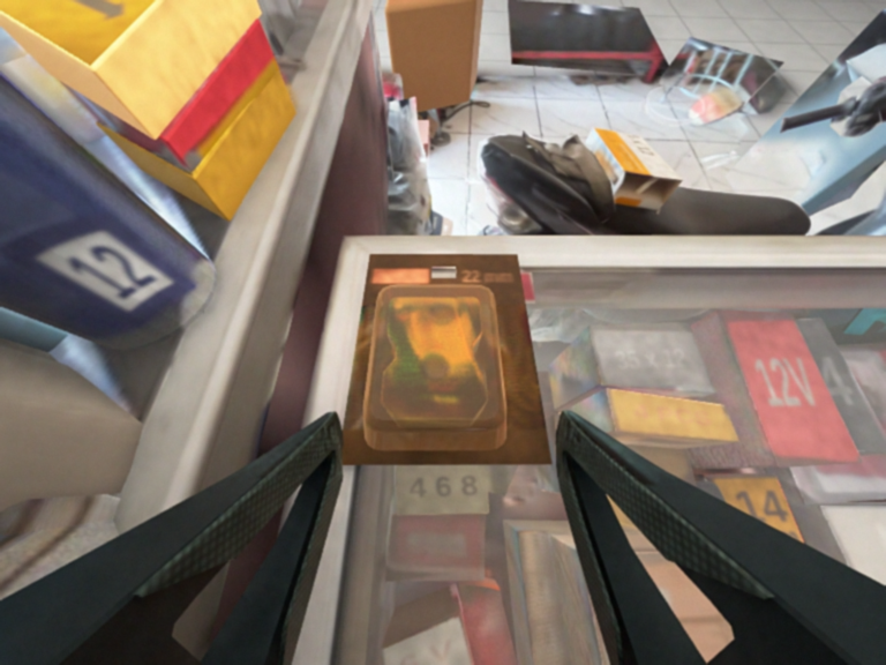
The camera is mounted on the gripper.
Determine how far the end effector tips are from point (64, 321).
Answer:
15.2 cm
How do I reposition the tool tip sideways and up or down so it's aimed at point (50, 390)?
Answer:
left: 14.0 cm, up: 0.8 cm
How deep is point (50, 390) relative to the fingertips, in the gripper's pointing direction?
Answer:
0.9 cm
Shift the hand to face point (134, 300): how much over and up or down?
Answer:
left: 12.7 cm, up: 3.1 cm
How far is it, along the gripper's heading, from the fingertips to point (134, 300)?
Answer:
3.8 cm
